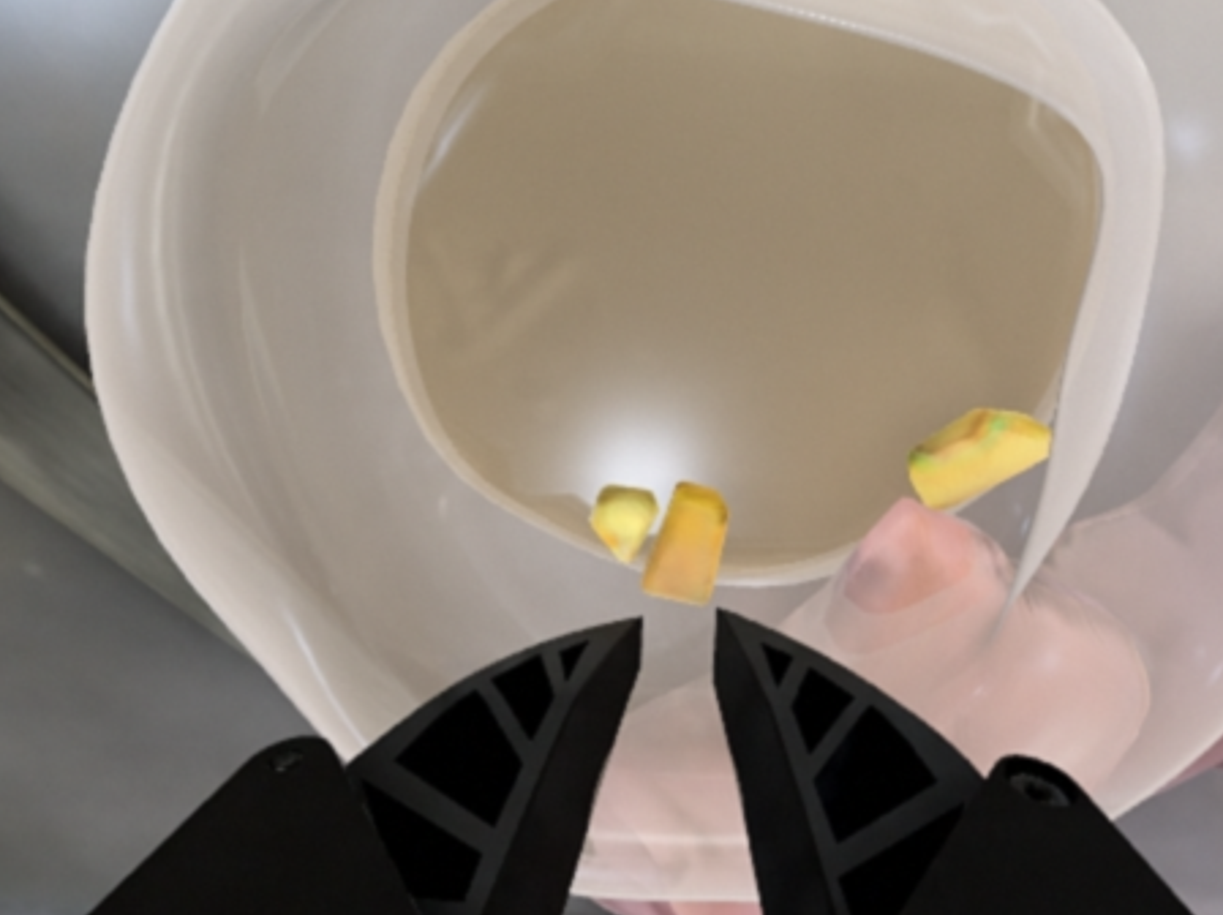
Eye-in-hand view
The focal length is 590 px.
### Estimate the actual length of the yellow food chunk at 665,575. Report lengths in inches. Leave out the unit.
1.1

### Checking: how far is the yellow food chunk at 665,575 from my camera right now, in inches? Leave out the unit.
5.2

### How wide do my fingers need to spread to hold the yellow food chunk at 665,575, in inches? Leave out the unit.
0.6

